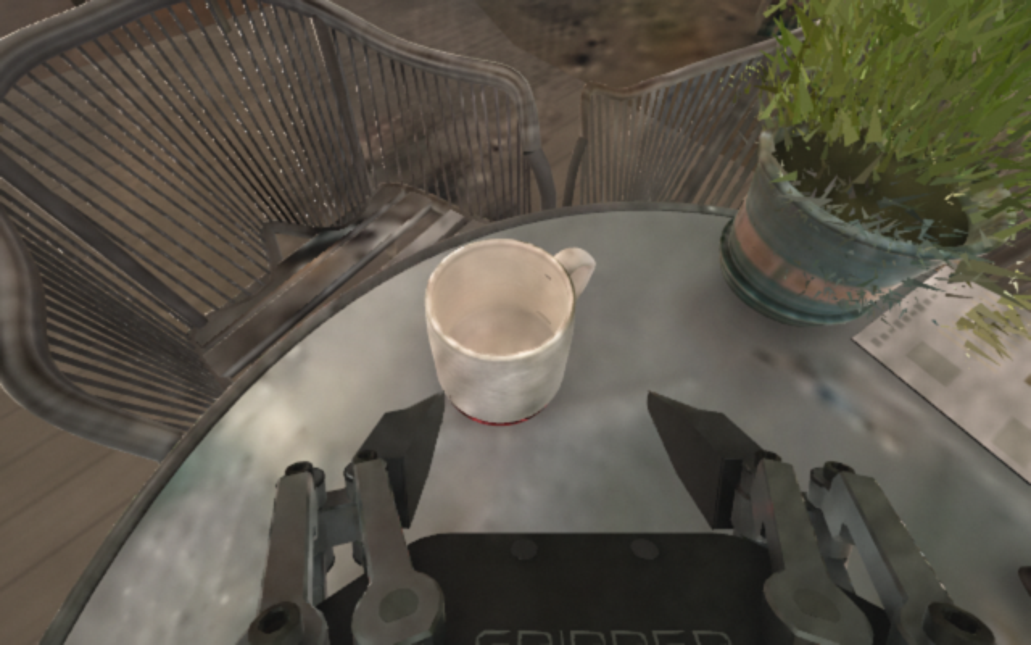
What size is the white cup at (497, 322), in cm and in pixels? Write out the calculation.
Real size ≈ 11.8 cm
Opposite edges: (470, 415), (521, 240)
Size in pixels = √((521 − 470)² + (415 − 240)²) = 182 px
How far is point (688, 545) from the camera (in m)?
0.069
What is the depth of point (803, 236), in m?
0.271
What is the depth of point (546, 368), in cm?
23.3
